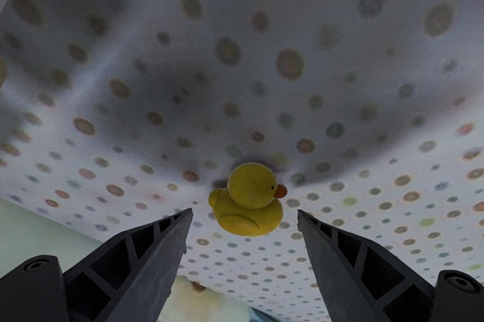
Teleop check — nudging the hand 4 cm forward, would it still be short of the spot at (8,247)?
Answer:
no
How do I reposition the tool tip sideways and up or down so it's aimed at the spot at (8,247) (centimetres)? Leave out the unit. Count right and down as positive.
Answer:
(-14.5, 2.8)
